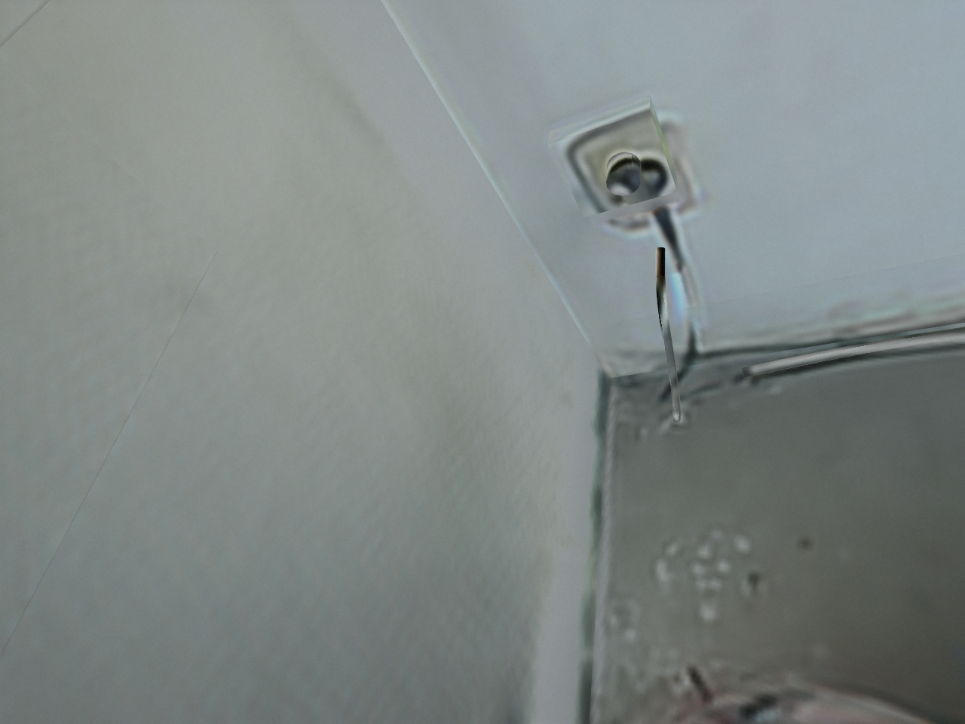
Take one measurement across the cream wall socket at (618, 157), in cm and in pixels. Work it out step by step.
True size ≈ 8.2 cm
Edges: (563, 176), (665, 142)
Size in the image = √((665 - 563)² + (176 - 142)²) = 108 px
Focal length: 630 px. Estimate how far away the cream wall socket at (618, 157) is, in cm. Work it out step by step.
Depth = focal length × true size / size in the image = 630 × 8.2 / 108 = 47.8 cm
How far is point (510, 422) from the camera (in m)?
0.514
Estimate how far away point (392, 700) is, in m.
0.339
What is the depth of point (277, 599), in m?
0.282
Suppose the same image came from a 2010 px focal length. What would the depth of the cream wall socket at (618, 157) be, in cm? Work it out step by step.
Depth = focal length × true size / size in the image = 2010 × 8.2 / 108 = 152.6 cm
